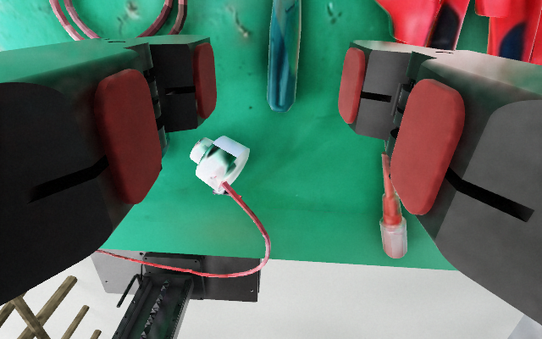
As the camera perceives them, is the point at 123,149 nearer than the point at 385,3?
Yes

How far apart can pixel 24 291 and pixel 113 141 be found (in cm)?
3.6

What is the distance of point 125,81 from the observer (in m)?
0.068

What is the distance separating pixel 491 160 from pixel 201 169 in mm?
152

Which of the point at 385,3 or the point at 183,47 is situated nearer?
the point at 183,47

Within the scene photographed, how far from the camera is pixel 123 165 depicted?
6.7cm

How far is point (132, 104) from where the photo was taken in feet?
0.235

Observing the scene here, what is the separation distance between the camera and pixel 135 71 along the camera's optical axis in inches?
2.88

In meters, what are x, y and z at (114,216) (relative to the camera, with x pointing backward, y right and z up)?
(-0.069, -0.039, -0.012)

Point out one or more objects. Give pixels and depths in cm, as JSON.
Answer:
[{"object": "teal handled screwdriver", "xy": [286, 30], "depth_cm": 15.0}, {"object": "white socket", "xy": [208, 154], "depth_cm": 17.3}, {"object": "red cable", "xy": [229, 191], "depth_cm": 17.9}]

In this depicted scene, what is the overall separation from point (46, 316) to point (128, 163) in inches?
71.38

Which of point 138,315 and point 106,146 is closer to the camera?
point 106,146

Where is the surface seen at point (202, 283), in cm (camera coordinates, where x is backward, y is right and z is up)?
(-85.5, -21.3, -35.7)

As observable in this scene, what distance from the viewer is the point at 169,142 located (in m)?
0.209

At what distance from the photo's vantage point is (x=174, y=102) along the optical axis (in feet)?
0.403

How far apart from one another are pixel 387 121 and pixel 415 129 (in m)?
0.050

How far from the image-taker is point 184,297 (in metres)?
0.734

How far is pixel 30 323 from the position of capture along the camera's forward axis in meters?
1.238
